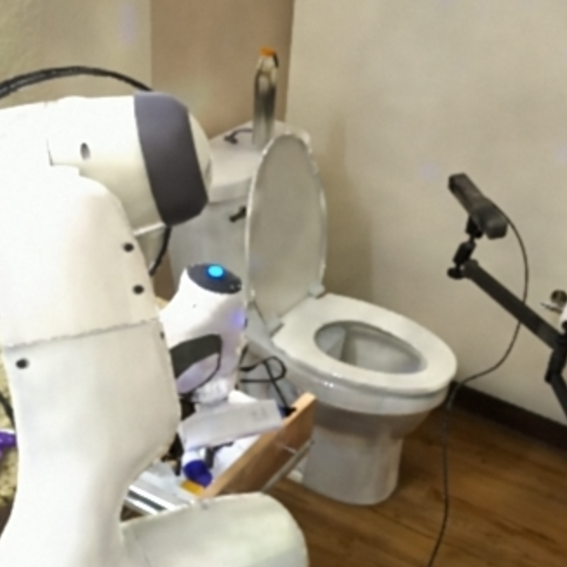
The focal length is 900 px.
Looking at the spot at (214, 421) and the spot at (555, 103), what sits nearer the lens is the spot at (214, 421).
How much farther the toilet seat @ (298, 331) is than the spot at (131, 18) from the camera: 30 centimetres.
Looking at the spot at (336, 152) and the toilet lid @ (284, 185), the camera sits closer to the toilet lid @ (284, 185).
The spot at (305, 505) has a depth from the camera of 230 centimetres.
The range from the camera to the spot at (348, 545) is 218 centimetres.
